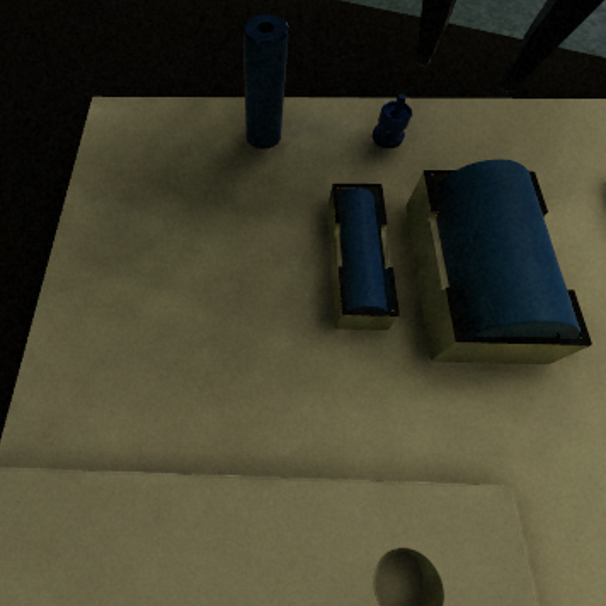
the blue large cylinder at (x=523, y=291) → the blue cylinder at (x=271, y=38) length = 0.114 metres
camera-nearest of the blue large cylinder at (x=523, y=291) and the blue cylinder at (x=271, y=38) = the blue large cylinder
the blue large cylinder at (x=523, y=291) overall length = 0.059 metres
